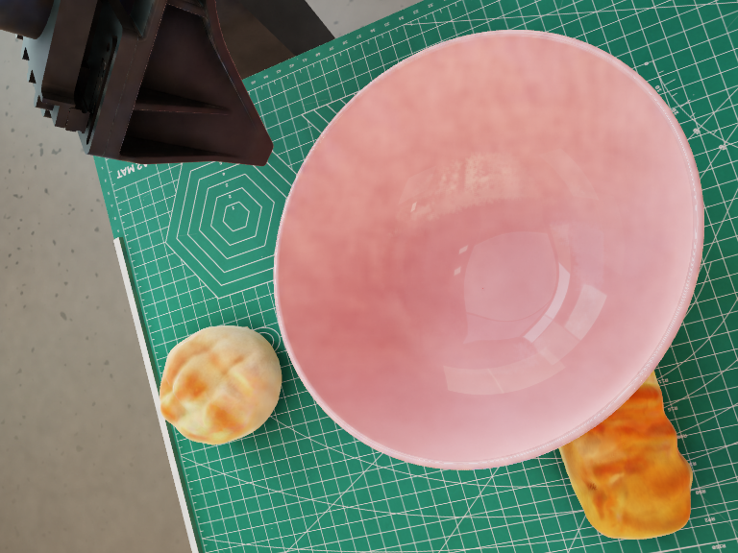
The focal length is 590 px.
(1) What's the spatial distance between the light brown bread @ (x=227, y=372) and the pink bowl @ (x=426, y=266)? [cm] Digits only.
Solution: 13.9
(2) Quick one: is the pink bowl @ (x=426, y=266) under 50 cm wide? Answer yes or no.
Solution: yes
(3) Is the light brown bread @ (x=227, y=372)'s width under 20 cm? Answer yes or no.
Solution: yes
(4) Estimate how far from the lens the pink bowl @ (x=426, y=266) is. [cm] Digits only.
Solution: 36.1
